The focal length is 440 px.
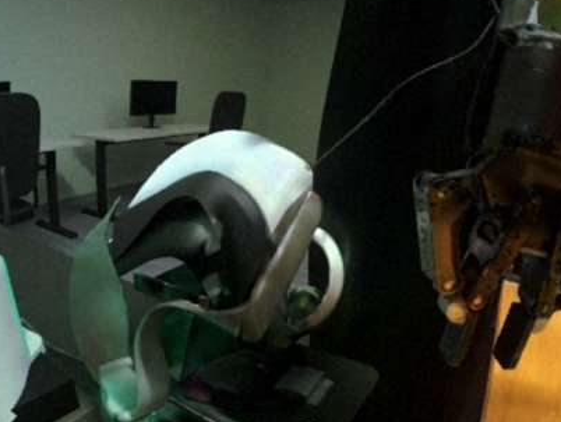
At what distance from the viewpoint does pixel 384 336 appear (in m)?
0.792

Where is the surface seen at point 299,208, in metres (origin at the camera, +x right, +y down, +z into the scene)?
(0.016, -0.002, 0.359)

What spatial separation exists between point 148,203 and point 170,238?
4.7 centimetres

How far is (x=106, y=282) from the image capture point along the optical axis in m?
0.284

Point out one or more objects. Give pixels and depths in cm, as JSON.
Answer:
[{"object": "curved white shell", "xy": [225, 203], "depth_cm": 35.7}, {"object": "off-white oval ring", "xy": [302, 312], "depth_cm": 42.8}]

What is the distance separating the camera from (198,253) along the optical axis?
0.356m

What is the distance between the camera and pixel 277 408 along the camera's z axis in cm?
33.8

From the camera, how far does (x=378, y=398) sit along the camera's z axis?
0.829 m

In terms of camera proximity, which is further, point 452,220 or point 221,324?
point 221,324

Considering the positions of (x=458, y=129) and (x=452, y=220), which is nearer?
(x=452, y=220)

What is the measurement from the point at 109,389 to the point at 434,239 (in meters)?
0.206

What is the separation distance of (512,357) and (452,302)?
0.058 metres

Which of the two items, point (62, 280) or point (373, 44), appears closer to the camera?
point (62, 280)

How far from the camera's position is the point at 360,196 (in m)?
0.741

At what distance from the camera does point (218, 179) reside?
14.66 inches

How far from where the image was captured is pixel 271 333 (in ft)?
1.440

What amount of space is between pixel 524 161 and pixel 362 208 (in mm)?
559

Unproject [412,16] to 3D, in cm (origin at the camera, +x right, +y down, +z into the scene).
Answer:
(20.9, -31.9, 63.9)
